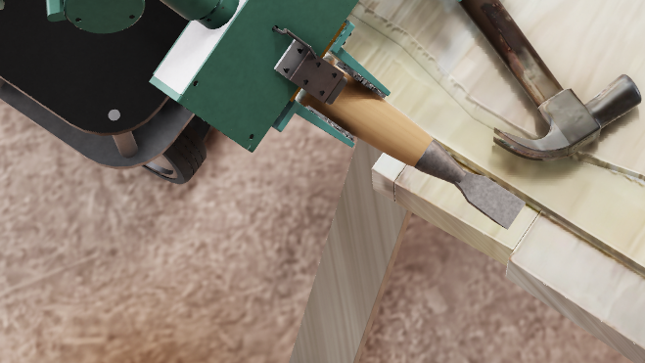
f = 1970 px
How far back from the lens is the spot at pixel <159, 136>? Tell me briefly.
Estimated at 2.11 m.
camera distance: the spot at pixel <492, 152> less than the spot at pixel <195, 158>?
yes
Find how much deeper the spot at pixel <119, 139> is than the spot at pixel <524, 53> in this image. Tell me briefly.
Close to 0.41 m.
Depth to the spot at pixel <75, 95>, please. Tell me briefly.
Around 2.02 m.
